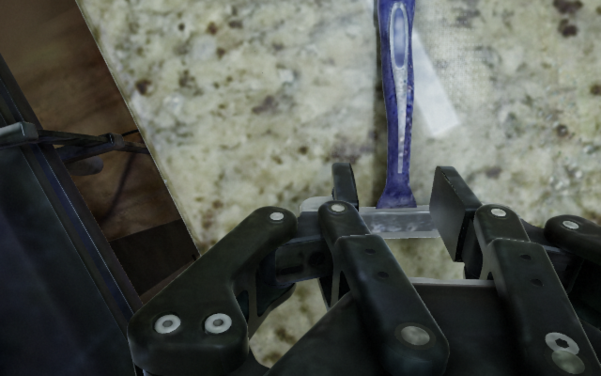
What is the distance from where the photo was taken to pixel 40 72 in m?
1.120

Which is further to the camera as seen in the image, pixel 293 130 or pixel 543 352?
pixel 293 130

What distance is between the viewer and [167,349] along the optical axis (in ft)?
0.261

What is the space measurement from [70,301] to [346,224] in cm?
27.6

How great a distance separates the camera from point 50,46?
111.7cm

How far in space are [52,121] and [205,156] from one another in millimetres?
1117

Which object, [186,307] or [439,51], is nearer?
[186,307]

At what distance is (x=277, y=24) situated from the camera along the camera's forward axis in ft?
0.661

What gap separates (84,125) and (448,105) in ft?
3.712

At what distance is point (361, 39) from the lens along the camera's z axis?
0.200 meters

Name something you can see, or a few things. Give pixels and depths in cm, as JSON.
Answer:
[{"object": "purple razor", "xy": [396, 33], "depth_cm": 18.5}]

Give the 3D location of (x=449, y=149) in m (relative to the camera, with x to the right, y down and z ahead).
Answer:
(0.071, -0.018, 0.200)

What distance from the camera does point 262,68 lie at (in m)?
0.202

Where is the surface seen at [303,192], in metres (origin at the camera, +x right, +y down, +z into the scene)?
(0.002, 0.002, 0.204)

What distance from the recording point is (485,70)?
0.652ft

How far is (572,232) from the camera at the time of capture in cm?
11.7

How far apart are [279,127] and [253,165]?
23mm
